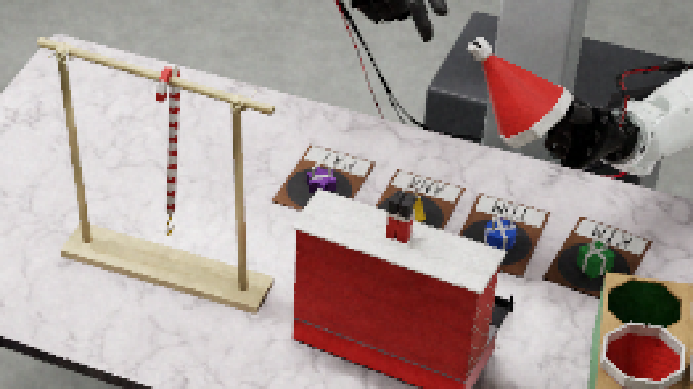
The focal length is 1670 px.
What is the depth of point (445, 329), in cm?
227.2
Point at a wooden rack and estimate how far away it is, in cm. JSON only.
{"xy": [136, 260], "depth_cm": 257.3}
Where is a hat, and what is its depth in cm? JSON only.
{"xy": [525, 101], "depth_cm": 227.1}
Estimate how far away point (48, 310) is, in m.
2.53
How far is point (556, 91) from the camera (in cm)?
228.1
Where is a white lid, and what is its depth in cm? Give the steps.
Pixel: (400, 239)
Opposite edges: (312, 197), (499, 262)
Apparent size = sqrt((499 - 312)^2 + (262 - 197)^2) = 198 px
Actual size ≈ 27.5 cm
Depth = focal length * actual size / apparent size = 1670 * 27.5 / 198 = 231.9 cm
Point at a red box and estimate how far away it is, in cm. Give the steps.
Pixel: (392, 318)
Opposite edges: (293, 302), (497, 337)
Apparent size = sqrt((497 - 293)^2 + (337 - 302)^2) = 207 px
Actual size ≈ 29.3 cm
Depth = focal length * actual size / apparent size = 1670 * 29.3 / 207 = 236.4 cm
